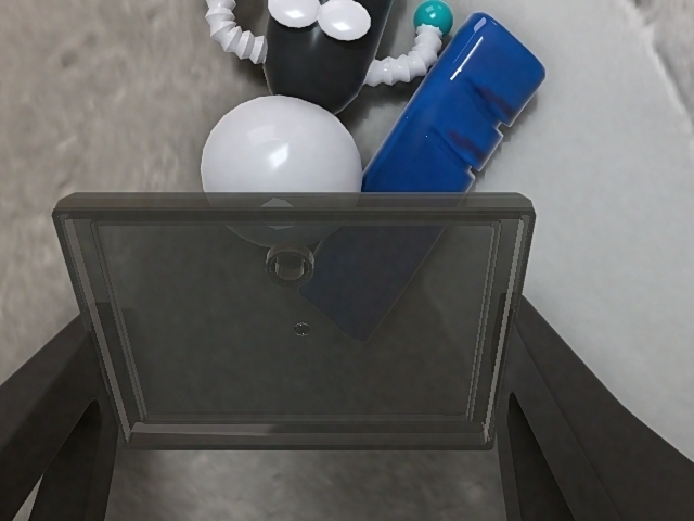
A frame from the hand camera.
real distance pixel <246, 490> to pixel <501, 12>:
3.5 inches
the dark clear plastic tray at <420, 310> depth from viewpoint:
4.6 inches
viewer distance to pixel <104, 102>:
5.0 inches
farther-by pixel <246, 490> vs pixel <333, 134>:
1.2 inches
